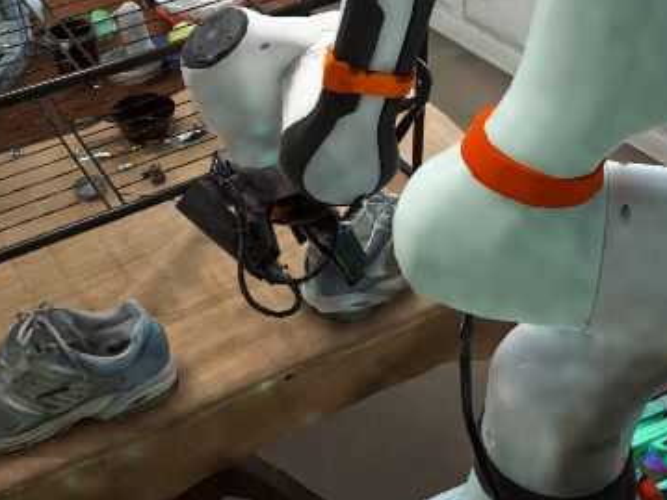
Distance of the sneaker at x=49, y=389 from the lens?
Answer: 955 mm.
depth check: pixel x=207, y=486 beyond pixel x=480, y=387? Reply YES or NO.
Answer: NO.
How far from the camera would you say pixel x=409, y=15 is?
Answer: 673 mm.
